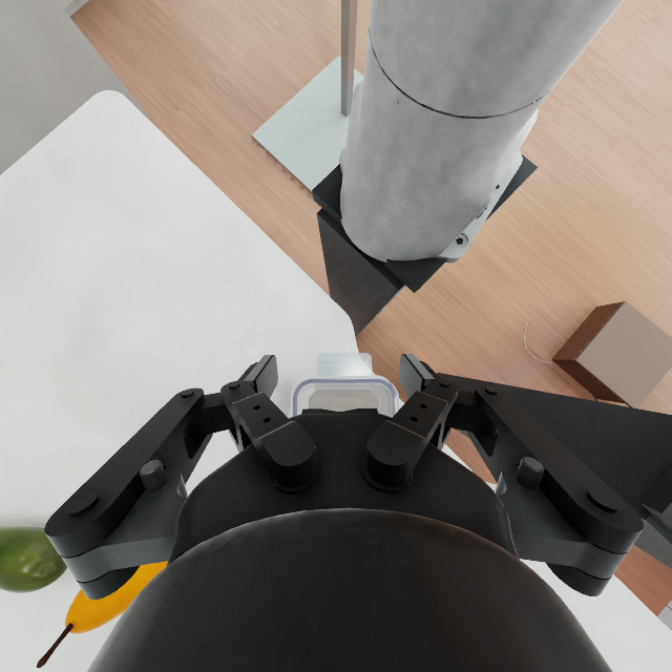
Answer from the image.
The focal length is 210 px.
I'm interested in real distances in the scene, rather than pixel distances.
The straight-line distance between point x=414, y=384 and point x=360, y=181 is 18 cm.
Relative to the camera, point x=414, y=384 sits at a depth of 12 cm.
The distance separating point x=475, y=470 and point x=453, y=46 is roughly 118 cm.
